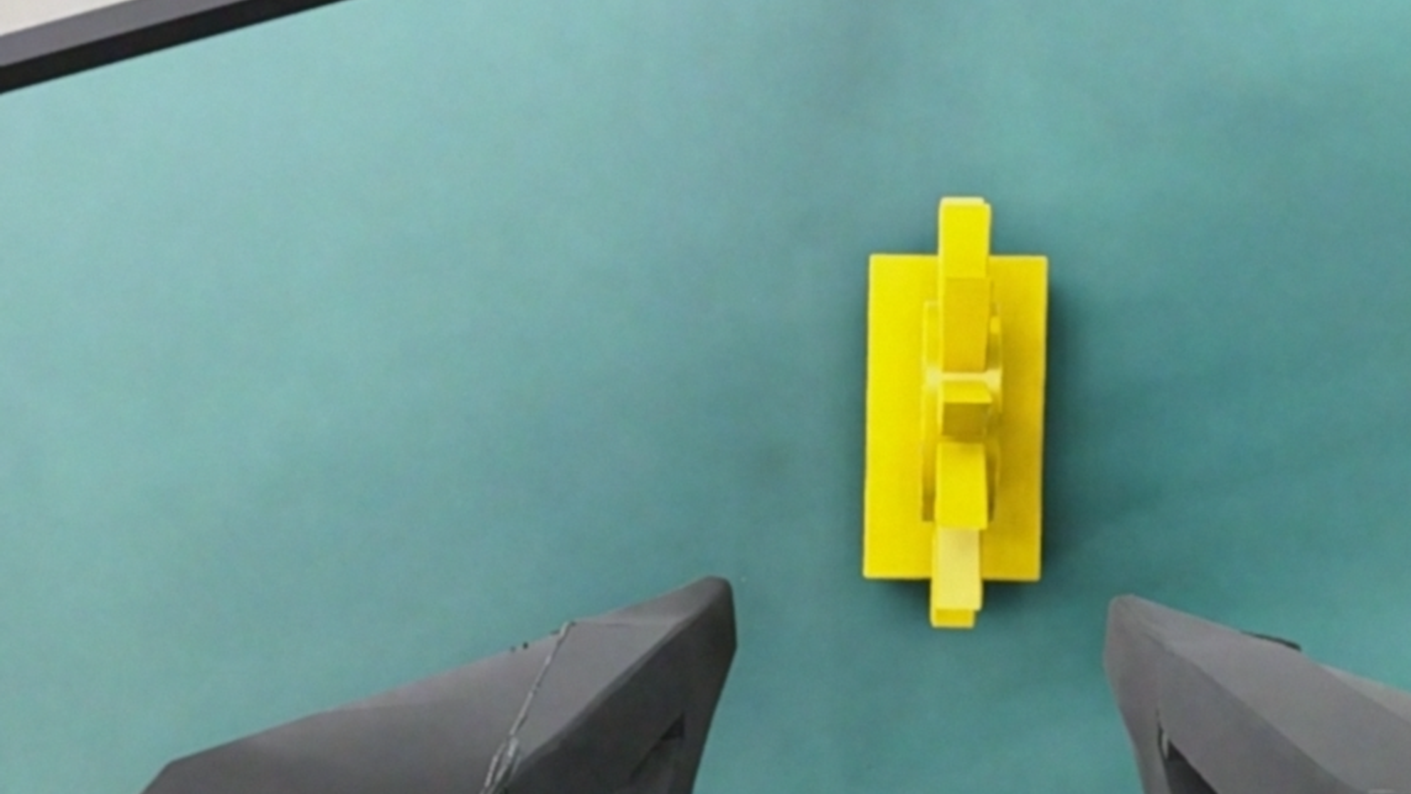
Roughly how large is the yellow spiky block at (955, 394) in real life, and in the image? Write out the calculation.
Actual size ≈ 5.8 cm
Edges: (951, 625), (959, 198)
Size in pixels = √((959 - 951)² + (625 - 198)²) = 427 px
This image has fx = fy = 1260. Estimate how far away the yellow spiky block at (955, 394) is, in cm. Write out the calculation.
Depth = focal length × actual size / size in pixels = 1260 × 5.8 / 427 = 17.1 cm
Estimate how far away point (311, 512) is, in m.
0.207
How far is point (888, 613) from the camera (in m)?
0.204
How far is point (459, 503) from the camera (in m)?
0.206
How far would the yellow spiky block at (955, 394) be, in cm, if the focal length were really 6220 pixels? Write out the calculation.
Depth = focal length × actual size / size in pixels = 6220 × 5.8 / 427 = 84.5 cm
